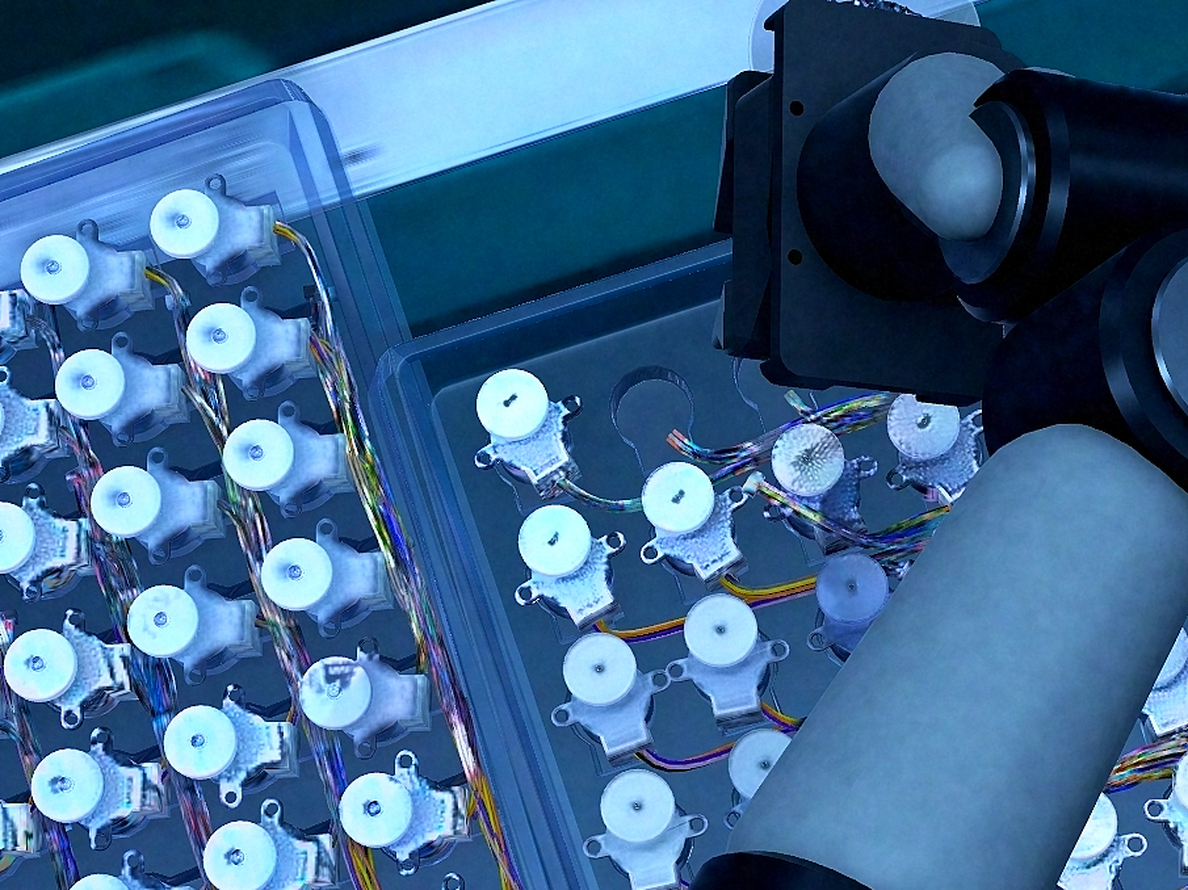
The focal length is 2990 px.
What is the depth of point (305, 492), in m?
0.920
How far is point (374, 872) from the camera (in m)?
0.895
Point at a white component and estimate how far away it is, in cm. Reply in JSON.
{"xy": [546, 460], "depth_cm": 91.7}
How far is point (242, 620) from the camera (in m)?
0.912
